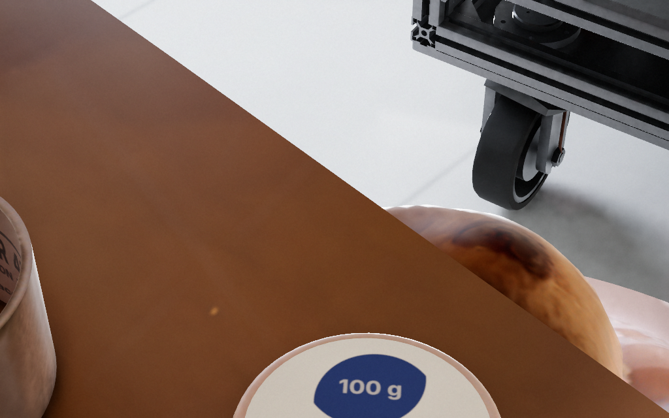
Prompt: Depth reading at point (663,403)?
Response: 20.3 in

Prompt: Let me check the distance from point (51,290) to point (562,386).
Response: 6.6 in

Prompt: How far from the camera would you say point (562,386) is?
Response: 17.0 in

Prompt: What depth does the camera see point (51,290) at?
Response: 18.1 in

